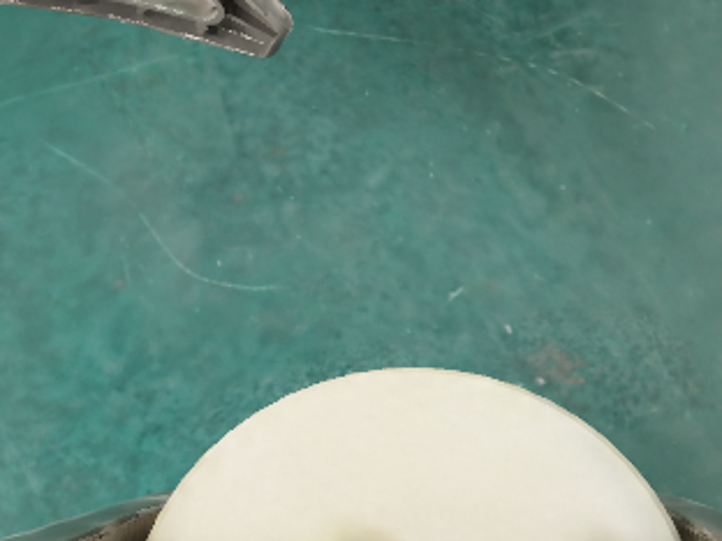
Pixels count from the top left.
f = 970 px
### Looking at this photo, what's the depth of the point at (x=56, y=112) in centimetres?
Relative to the camera, the point at (x=56, y=112) sits at a depth of 38.1cm.

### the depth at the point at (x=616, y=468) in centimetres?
In camera coordinates, the point at (x=616, y=468) has a depth of 8.6cm.

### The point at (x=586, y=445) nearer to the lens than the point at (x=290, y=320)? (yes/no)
yes

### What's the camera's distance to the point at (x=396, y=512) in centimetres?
The distance between the camera and the point at (x=396, y=512) comes out to 8.4cm.

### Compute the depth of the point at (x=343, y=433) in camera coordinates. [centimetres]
The point at (x=343, y=433) has a depth from the camera of 8.9cm.

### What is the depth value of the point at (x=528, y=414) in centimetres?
Seen from the camera, the point at (x=528, y=414) lies at a depth of 8.9cm.

